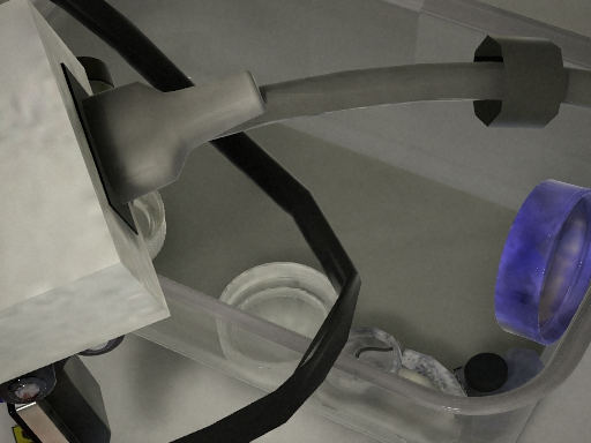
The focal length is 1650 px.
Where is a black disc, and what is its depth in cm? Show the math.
Position in the image: (494, 376)
Opposite edges: (464, 373), (509, 373)
Apparent span = 509 - 464 = 45 px
True span ~ 1.1 cm
Depth = focal length * true span / apparent span = 1650 * 1.1 / 45 = 40.3 cm
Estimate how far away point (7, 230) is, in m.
0.177
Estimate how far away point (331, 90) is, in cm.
19.1
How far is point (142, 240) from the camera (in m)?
0.195
